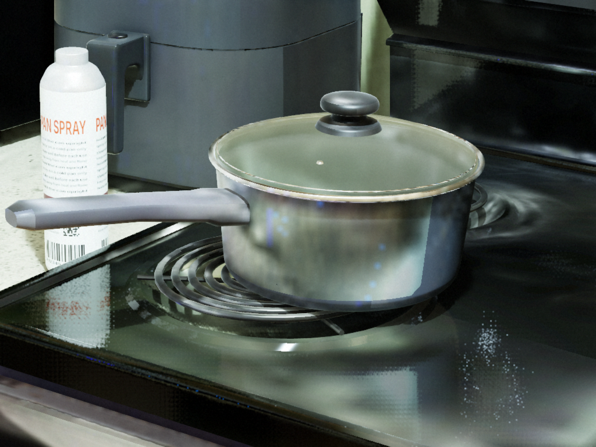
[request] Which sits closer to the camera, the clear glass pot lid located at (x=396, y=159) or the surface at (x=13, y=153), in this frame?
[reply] the clear glass pot lid located at (x=396, y=159)
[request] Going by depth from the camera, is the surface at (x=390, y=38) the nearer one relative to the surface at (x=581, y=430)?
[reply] no
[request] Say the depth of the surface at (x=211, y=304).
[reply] 1213 mm
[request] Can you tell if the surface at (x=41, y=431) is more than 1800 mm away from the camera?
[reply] no
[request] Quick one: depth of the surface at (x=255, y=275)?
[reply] 1204 mm
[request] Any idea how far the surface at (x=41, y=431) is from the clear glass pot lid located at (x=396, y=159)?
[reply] 304 mm
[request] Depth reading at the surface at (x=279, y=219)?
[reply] 1172 mm
